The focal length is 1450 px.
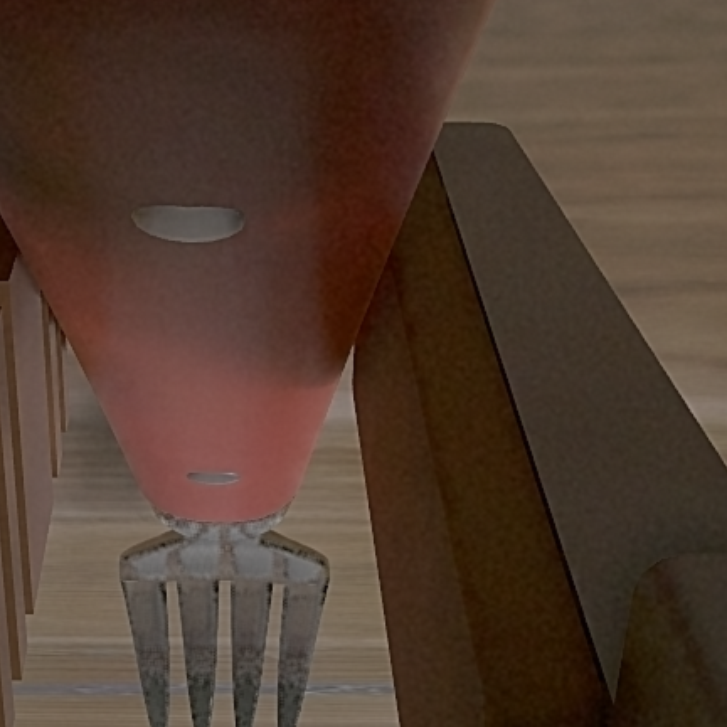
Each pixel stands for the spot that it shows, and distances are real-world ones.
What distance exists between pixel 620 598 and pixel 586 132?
0.252 ft

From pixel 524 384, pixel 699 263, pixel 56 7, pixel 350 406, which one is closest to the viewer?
pixel 56 7

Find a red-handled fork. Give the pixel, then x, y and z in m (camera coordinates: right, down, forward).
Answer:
(115, 41), at (-0.005, -0.007, 0.031)

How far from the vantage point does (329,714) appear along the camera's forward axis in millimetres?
480

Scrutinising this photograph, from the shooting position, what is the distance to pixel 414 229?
6.1 centimetres

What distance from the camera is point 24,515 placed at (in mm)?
59

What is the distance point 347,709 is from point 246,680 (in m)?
0.27

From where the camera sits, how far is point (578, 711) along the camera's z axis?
0.123ft

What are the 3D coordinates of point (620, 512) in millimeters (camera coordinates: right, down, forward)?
(8, 4, 44)

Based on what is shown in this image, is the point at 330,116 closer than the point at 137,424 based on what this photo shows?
Yes

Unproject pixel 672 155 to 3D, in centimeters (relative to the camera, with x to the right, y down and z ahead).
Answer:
(2.5, -1.7, 11.7)

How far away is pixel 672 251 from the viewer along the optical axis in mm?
135

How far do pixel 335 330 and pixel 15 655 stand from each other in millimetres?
19

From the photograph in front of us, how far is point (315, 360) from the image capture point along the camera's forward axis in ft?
0.21

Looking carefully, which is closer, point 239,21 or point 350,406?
point 239,21

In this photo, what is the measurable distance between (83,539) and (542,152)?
0.473ft

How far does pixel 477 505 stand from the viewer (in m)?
0.04

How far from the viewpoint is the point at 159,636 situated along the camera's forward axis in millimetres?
192
